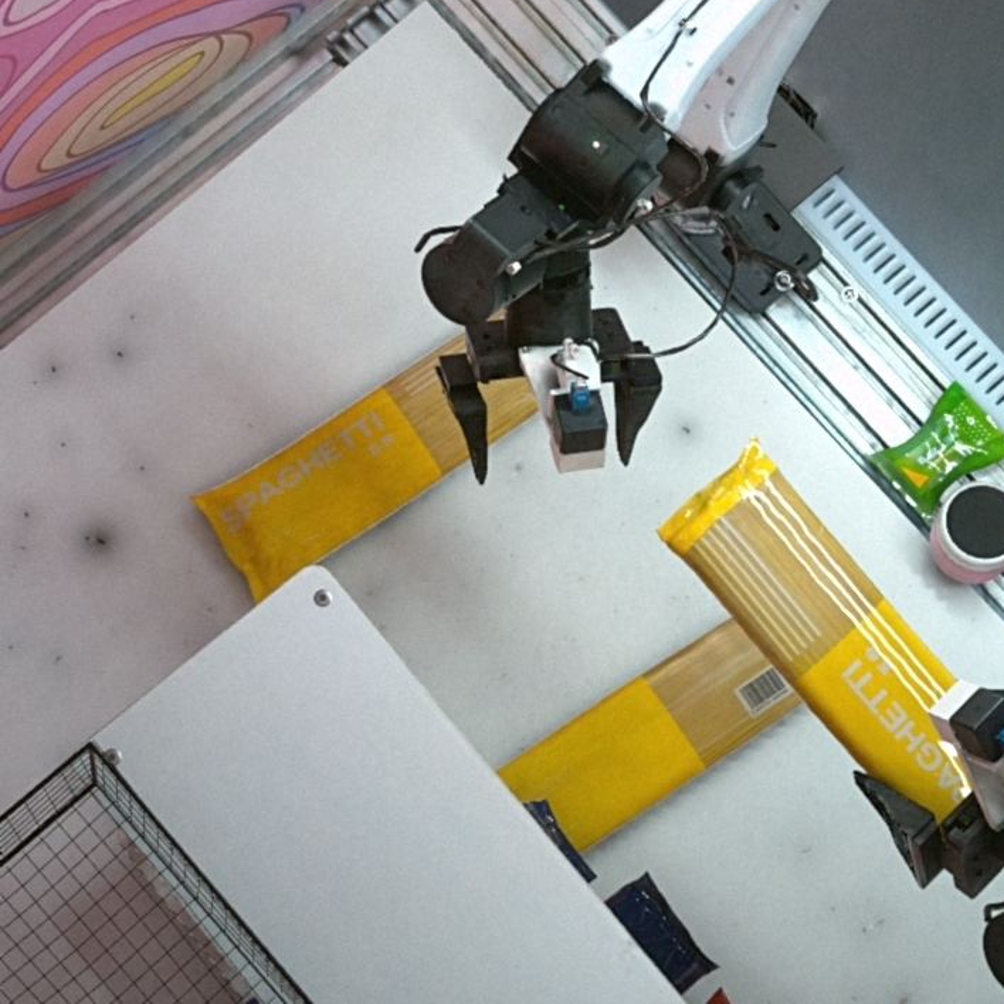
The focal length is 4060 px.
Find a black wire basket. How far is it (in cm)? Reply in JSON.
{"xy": [58, 769], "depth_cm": 237.0}
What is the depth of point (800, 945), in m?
2.804
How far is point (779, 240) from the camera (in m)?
2.934
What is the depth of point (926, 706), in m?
2.528
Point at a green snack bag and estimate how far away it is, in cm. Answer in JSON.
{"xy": [939, 441], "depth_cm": 289.7}
